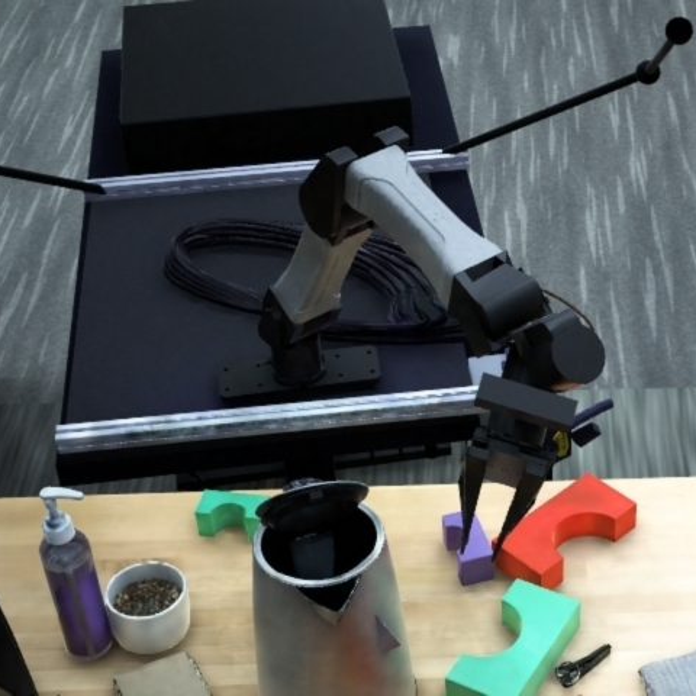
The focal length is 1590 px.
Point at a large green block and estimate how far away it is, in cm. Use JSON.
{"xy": [503, 672], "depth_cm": 153.6}
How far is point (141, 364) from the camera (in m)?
2.03
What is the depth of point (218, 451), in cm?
192.4
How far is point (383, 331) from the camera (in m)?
2.04
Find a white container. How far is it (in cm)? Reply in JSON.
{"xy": [138, 605], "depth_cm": 160.6}
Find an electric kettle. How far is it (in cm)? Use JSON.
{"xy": [342, 619], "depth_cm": 140.5}
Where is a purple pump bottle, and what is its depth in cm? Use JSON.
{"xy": [71, 587], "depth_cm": 152.8}
